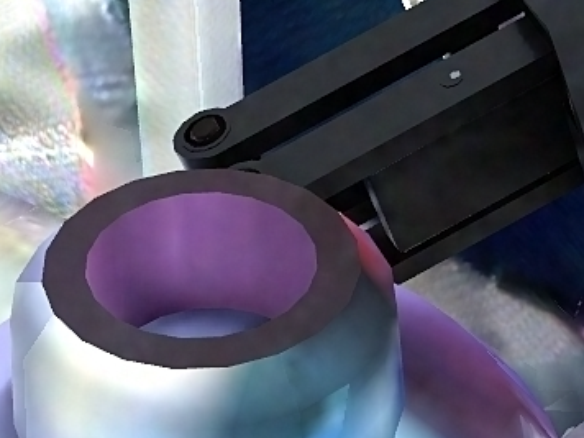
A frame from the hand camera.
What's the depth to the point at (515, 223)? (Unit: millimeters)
About 647 mm
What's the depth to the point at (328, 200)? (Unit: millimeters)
About 174 mm
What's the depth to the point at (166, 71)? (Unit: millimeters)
About 642 mm
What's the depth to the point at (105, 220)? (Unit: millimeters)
About 115 mm
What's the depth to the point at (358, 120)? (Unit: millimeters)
About 158 mm
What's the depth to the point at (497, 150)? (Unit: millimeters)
About 160 mm
